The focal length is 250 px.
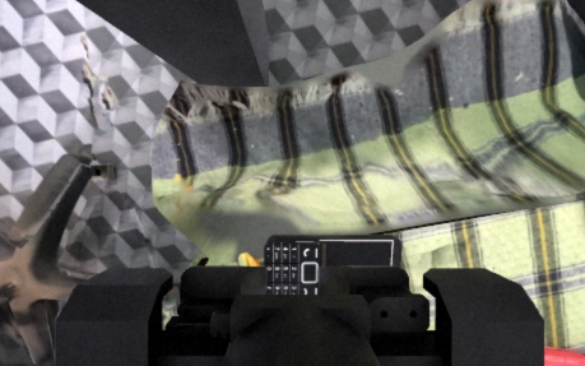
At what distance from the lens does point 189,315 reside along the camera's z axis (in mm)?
115

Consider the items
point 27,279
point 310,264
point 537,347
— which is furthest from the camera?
point 27,279

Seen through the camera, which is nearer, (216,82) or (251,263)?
(251,263)

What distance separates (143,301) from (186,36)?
29.5cm

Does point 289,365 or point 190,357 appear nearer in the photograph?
point 289,365

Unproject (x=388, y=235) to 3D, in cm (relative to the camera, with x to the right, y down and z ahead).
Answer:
(8.6, 4.7, 23.1)

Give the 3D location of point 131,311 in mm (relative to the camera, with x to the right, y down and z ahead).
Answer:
(-59, 47, 93)

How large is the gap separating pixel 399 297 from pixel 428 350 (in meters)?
0.022

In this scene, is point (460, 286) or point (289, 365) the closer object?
point (289, 365)

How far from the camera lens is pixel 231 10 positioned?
23.0 cm

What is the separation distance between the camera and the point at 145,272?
113 millimetres

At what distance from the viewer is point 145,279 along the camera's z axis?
10.4 cm

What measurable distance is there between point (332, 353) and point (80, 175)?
2.593 ft

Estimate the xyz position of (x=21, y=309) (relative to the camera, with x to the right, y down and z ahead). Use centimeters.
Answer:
(-68.8, 31.9, 63.4)

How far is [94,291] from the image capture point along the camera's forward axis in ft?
0.320

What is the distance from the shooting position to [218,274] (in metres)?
0.122

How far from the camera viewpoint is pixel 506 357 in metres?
0.093

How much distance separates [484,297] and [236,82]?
0.514m

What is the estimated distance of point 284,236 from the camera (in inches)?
8.85

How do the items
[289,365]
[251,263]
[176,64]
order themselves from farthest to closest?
[176,64] → [251,263] → [289,365]

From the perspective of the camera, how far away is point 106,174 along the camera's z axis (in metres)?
0.651

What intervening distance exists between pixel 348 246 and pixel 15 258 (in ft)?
2.740

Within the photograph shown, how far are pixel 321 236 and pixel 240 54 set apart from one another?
27.4 cm
